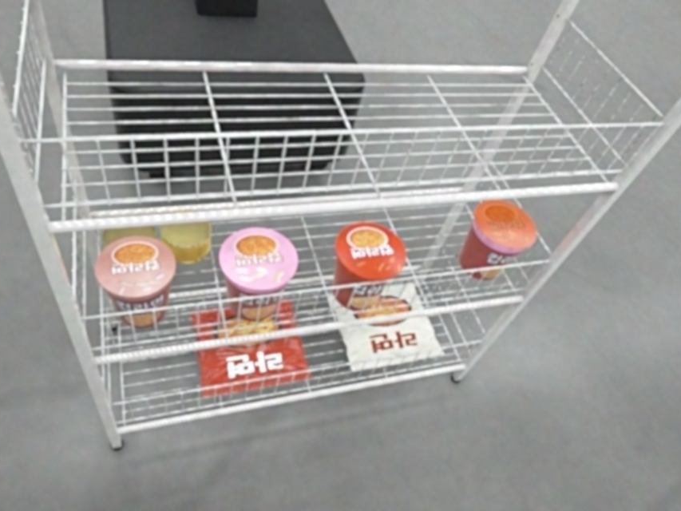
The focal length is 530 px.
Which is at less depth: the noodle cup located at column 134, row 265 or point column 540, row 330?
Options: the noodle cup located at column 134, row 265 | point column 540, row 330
the noodle cup located at column 134, row 265
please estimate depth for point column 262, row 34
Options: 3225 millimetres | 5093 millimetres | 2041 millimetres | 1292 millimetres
1292 millimetres
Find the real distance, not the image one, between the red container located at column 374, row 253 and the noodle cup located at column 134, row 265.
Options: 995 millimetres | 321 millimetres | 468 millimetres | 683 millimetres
321 millimetres
